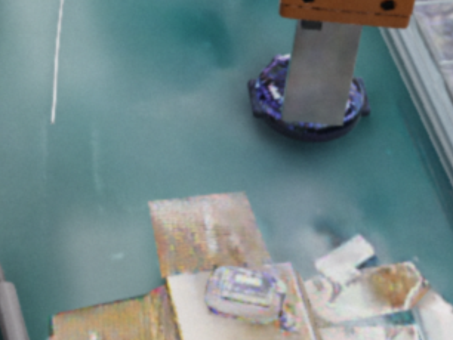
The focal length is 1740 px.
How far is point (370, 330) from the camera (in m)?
0.631
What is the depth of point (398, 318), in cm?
63.6
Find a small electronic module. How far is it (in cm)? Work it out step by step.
Pixel: (230, 294)
Edge pixels: (206, 287), (285, 302)
Size in the image = √((285 - 206)² + (302 - 287)²) = 80 px
Actual size ≈ 2.9 cm
Distance from the camera = focal length × actual size / size in the image = 1740 × 2.9 / 80 = 63.1 cm
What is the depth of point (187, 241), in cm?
65.5
